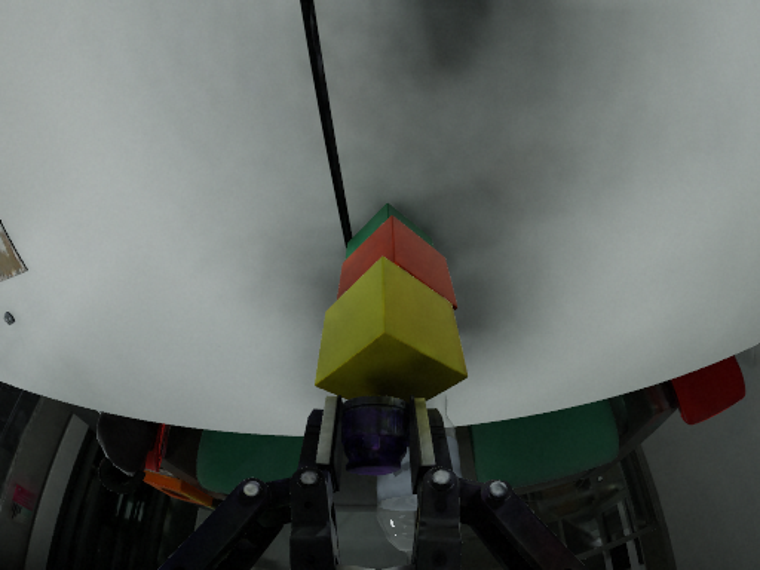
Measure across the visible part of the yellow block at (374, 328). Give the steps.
Real span ≈ 6.8 cm
Endpoints: (323, 325), (458, 334)
Span in pixels = √((458 - 323)² + (334 - 325)²) = 135 px
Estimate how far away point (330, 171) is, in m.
0.23
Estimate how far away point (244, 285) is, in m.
0.30
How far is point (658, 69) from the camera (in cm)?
15.4
